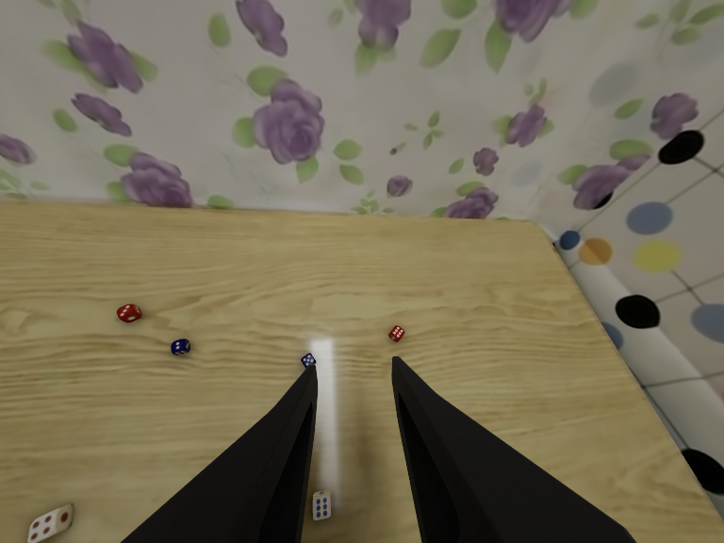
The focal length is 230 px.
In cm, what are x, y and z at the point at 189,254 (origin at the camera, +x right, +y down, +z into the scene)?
(-22.1, -2.2, 29.4)

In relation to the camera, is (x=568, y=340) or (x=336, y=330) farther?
(x=568, y=340)

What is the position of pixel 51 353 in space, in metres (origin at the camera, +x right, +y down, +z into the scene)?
(-0.296, 0.079, 0.218)

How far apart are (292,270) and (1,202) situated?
15.11 inches

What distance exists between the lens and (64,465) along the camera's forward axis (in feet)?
0.596

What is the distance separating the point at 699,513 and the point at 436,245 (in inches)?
14.72

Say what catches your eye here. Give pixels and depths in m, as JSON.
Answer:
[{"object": "white die", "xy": [56, 522], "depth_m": 0.158}]

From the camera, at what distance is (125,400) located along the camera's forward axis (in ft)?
0.683

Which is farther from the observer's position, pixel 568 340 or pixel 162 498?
pixel 568 340

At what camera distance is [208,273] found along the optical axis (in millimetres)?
283

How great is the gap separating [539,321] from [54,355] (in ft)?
1.786

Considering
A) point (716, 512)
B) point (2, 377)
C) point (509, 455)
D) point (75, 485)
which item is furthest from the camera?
point (716, 512)

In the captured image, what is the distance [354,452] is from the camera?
0.211m

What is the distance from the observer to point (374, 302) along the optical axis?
11.59 inches

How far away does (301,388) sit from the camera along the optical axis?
0.268 ft

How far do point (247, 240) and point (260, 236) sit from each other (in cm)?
1.8

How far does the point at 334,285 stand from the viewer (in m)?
0.299

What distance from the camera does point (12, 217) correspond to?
287mm
